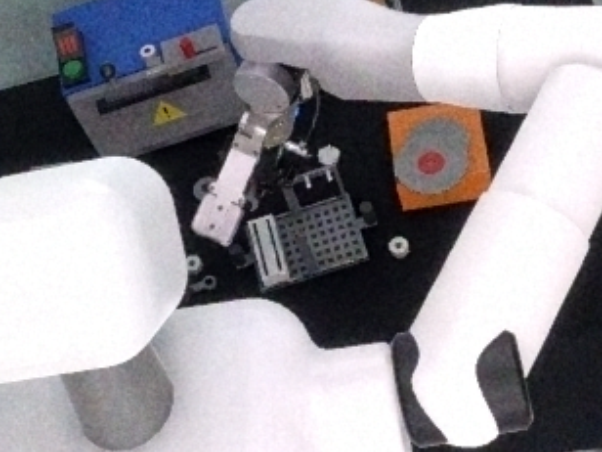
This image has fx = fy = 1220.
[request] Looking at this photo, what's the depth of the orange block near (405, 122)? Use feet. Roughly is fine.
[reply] 5
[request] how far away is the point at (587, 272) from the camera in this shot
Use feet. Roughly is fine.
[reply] 5
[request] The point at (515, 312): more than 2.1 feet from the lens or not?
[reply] Yep
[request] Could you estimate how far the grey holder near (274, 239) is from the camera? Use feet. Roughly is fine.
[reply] 5
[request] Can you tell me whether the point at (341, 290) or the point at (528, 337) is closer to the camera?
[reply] point at (528, 337)
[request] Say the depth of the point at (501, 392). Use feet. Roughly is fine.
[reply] 3
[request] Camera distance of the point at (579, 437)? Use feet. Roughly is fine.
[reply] 5
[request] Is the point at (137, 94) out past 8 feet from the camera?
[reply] Nope
